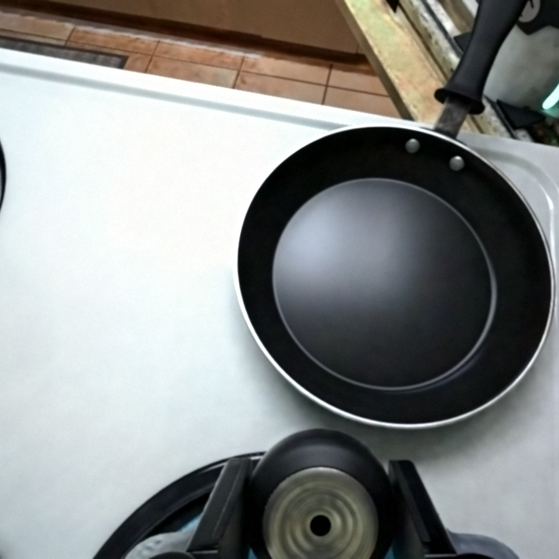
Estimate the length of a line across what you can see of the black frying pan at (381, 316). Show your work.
True size: about 20.2 cm
Edges: (235, 235), (530, 206)
Apparent size = sqrt((530 - 235)^2 + (235 - 206)^2) = 296 px
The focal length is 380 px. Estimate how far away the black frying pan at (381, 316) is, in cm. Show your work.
Depth = focal length * true size / apparent size = 380 * 20.2 / 296 = 25.9 cm
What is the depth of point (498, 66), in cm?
48.6
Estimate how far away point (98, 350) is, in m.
0.260
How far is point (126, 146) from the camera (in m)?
0.314
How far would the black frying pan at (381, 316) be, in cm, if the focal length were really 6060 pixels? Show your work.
Depth = focal length * true size / apparent size = 6060 * 20.2 / 296 = 413.6 cm
